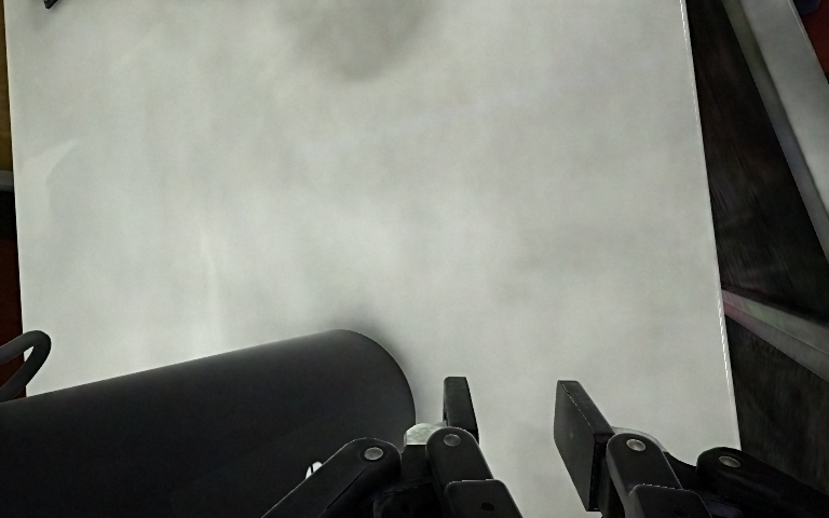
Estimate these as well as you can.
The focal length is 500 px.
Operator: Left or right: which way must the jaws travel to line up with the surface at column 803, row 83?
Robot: right
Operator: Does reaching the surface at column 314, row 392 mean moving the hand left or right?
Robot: left
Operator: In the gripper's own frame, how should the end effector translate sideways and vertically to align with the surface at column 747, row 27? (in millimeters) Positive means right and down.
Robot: 128, -145
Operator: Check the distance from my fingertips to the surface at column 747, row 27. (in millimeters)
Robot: 221
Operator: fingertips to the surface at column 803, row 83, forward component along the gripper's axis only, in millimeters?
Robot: 89
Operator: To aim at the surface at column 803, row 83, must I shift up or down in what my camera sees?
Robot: up
